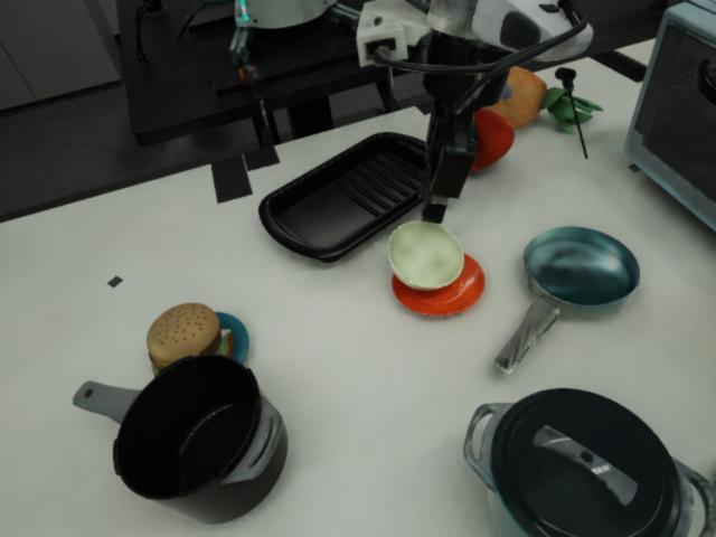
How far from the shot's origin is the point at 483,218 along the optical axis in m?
0.612

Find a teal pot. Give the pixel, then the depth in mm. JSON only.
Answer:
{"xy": [511, 527], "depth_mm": 318}

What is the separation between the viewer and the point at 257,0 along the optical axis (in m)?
0.819

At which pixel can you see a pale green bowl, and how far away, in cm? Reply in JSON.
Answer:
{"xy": [431, 245], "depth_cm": 55.7}

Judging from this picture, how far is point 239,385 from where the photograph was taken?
43.8 cm

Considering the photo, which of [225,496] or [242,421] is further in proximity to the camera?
[242,421]

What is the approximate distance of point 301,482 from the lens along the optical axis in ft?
1.371

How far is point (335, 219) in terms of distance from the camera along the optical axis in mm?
639

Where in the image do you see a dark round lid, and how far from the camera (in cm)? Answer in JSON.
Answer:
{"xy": [620, 482], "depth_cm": 30.2}

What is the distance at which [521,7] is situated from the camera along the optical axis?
0.359 meters

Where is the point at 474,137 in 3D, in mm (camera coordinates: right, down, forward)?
(148, -166, 629)

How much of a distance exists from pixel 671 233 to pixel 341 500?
1.504 ft

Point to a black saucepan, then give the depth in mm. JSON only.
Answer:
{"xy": [184, 431], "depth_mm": 446}

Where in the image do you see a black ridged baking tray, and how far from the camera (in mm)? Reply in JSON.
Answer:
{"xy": [369, 182], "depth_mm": 680}

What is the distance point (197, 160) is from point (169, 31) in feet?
4.029

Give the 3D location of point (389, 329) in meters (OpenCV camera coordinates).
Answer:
(0.033, 0.063, 0.515)

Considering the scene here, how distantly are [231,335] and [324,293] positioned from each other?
4.41 inches

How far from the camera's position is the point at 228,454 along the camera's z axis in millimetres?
429

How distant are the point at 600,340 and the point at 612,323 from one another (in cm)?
2.5

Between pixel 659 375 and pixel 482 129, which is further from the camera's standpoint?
pixel 482 129

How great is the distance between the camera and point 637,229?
57.0 cm

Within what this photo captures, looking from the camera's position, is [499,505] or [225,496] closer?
[499,505]
